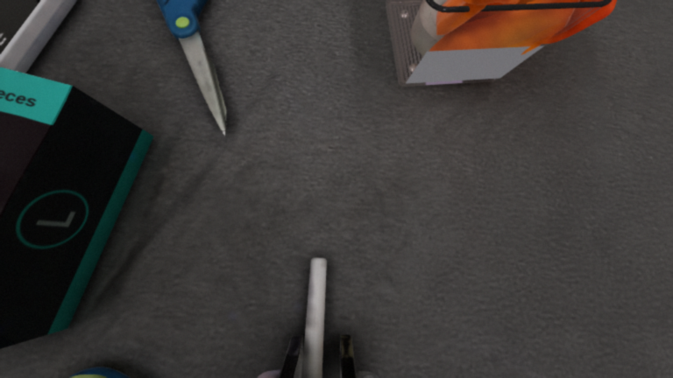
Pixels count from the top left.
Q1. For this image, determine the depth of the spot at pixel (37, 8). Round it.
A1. Close to 7 inches.

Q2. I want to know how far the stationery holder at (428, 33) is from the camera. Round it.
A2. The stationery holder at (428, 33) sits about 5 inches away.

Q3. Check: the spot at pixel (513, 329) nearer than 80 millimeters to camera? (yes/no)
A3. no

